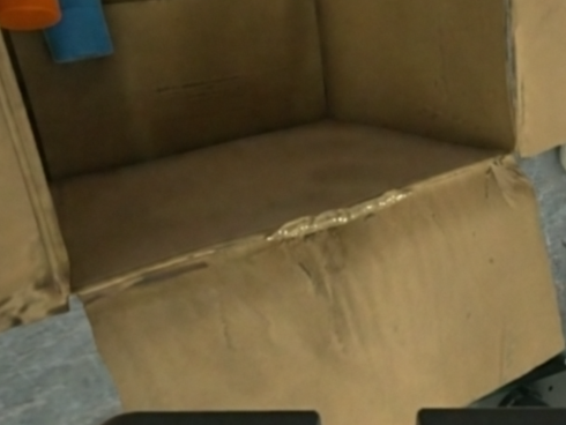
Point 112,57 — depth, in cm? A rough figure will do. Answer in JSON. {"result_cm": 32}
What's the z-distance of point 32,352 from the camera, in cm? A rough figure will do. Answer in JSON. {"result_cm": 35}
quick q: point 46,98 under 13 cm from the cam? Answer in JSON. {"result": false}
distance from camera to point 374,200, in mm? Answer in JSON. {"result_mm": 204}
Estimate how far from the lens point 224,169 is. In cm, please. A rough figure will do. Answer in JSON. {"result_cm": 29}
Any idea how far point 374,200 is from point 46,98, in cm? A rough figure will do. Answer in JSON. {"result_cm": 20}
